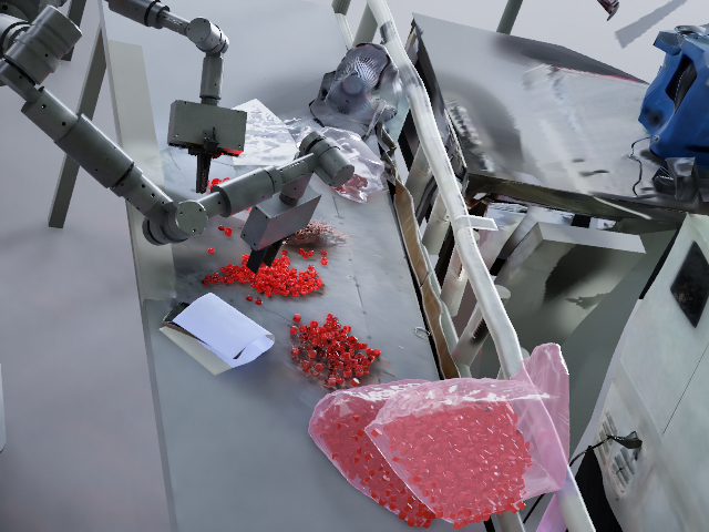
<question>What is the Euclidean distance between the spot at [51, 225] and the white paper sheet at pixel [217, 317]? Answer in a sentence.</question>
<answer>My estimate is 1.6 m.</answer>
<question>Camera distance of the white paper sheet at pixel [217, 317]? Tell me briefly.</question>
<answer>3.5 m or so.</answer>
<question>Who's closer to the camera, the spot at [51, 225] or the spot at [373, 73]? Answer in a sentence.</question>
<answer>The spot at [373, 73] is in front.</answer>
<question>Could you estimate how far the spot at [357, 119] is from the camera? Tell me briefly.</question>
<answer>Estimated at 4.3 m.</answer>
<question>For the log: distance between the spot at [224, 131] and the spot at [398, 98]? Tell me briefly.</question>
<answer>About 0.6 m apart.</answer>
